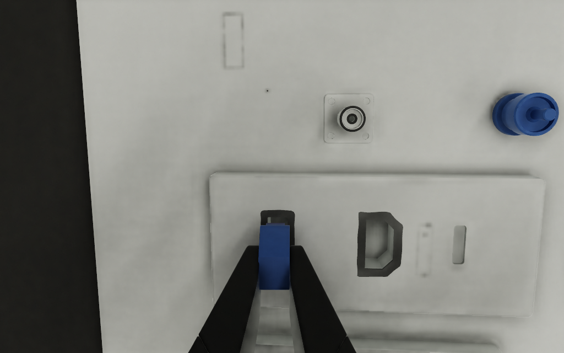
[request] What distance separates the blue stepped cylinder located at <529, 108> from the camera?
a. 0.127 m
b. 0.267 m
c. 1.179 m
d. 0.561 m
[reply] a. 0.127 m
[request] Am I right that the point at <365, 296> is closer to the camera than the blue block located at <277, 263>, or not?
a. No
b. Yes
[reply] a. No
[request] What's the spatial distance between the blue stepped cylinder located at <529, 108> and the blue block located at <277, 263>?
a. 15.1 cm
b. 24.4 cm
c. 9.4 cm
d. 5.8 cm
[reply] c. 9.4 cm
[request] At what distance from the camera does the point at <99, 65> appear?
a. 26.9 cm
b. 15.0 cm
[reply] b. 15.0 cm
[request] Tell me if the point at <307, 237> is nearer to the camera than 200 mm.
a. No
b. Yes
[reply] b. Yes
